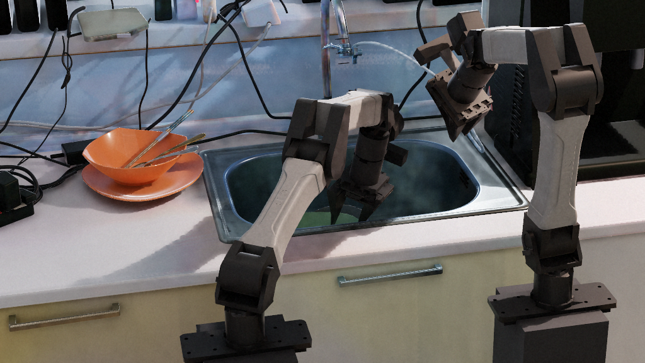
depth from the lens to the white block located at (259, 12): 2.53 m
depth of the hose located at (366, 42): 2.39 m
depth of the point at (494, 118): 2.57 m
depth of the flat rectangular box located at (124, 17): 2.56 m
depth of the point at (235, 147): 2.60 m
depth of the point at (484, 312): 2.30 m
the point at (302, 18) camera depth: 2.60 m
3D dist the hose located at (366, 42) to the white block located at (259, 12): 0.27 m
